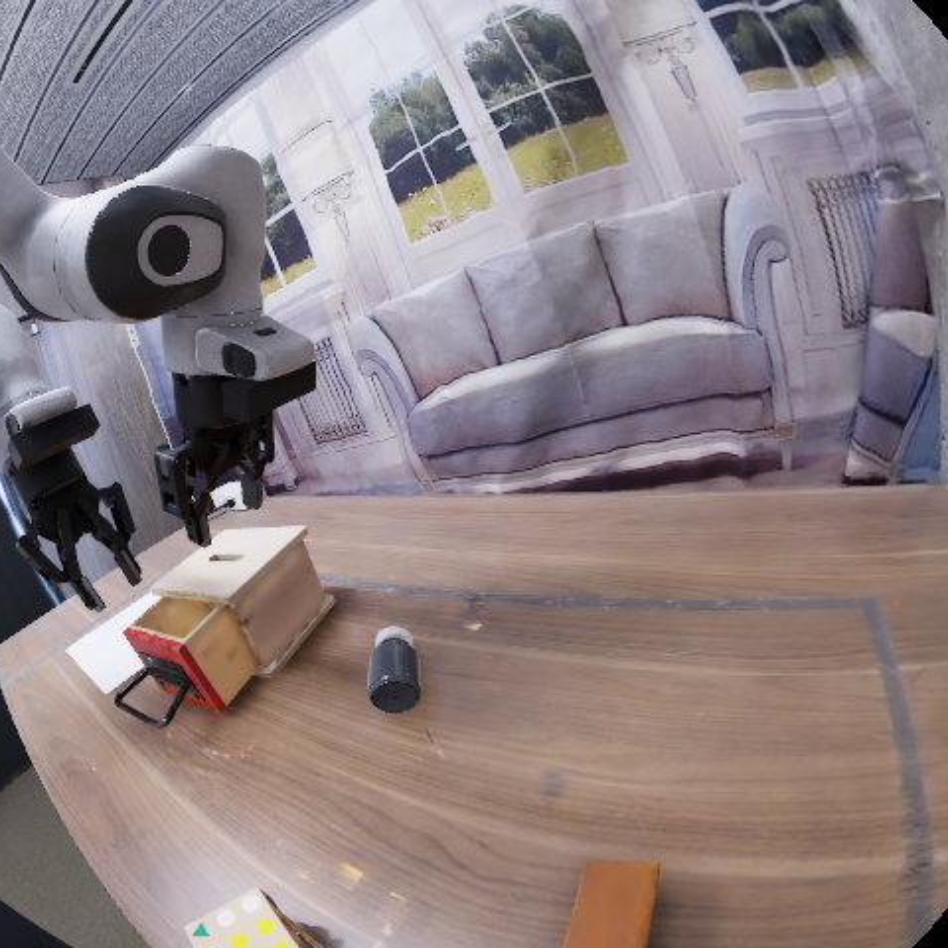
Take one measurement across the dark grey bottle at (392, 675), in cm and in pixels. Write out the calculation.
Actual span ≈ 4.5 cm
Edge pixels: (367, 675), (420, 675)
Span in pixels = 420 - 367 = 53 px
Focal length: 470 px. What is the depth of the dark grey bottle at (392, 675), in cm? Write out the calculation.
Depth = focal length * actual span / span in pixels = 470 * 4.5 / 53 = 39.9 cm
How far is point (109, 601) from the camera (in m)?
0.748
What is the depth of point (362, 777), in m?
0.321
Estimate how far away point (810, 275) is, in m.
0.394
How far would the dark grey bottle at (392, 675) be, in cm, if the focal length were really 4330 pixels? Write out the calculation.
Depth = focal length * actual span / span in pixels = 4330 * 4.5 / 53 = 367.6 cm
